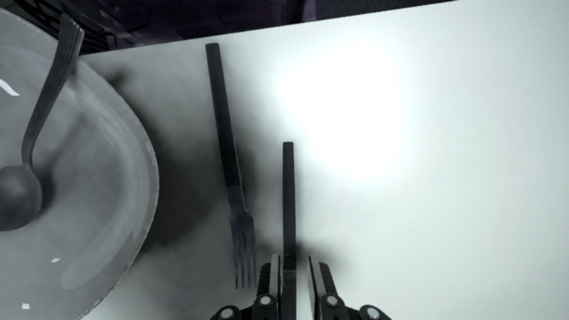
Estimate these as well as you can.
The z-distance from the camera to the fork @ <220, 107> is 0.145 metres.
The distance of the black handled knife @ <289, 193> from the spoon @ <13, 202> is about 0.229 metres.
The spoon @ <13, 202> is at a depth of 0.157 metres.
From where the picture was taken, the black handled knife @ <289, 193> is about 0.157 metres away.
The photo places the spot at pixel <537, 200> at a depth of 0.161 metres.
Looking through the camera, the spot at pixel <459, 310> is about 0.173 metres away.
